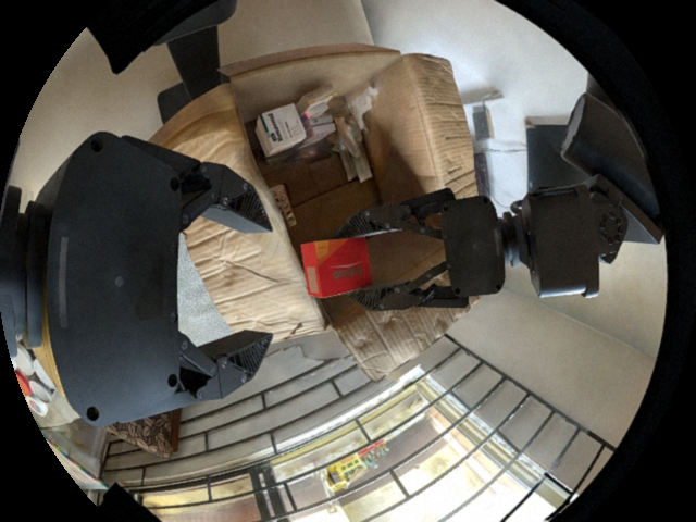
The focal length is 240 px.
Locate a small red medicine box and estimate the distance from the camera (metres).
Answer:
(325, 259), 0.230 metres

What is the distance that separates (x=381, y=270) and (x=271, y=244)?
8.17 inches

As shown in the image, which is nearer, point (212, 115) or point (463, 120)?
point (212, 115)

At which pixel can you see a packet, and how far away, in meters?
(355, 166), 0.514 meters

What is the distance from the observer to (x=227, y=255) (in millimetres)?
279

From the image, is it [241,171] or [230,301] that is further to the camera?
[230,301]

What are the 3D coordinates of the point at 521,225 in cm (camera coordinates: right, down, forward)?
(11.9, -2.4, 13.6)

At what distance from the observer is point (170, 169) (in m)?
0.063

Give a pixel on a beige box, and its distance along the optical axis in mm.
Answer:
(303, 104), 319 mm

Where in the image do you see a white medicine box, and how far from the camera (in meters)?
(276, 134), 0.345 meters

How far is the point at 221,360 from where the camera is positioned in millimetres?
109

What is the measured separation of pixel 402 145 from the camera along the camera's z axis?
41.0 centimetres

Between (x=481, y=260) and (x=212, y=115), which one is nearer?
(x=481, y=260)

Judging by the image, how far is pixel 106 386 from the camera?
0.034 m

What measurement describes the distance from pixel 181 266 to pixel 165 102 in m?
1.138

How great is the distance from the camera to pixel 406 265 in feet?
1.314

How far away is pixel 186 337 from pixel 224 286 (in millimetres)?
230

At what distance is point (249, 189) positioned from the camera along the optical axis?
150mm

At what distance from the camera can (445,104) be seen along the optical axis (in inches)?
13.46

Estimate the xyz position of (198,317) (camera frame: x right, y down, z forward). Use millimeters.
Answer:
(-339, 127, 466)

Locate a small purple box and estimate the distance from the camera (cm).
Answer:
(312, 133), 34.8 cm

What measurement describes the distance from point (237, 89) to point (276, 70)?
55 mm
